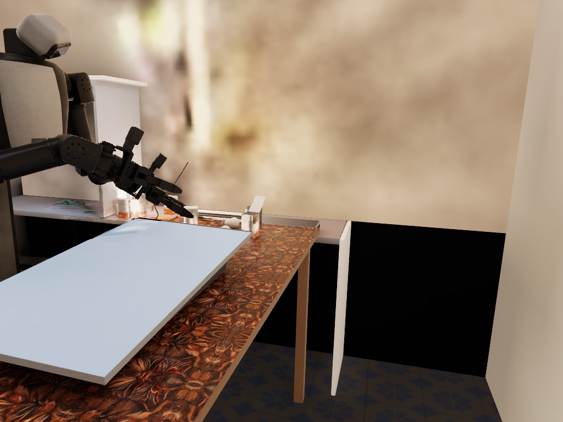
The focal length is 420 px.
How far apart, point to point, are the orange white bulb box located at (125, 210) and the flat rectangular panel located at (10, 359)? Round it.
~1.3m

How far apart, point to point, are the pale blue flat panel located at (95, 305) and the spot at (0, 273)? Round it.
~0.9m

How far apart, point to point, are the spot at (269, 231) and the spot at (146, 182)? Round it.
~0.5m

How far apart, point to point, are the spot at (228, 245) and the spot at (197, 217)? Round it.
~0.4m

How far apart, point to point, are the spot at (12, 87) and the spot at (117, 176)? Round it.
~0.4m

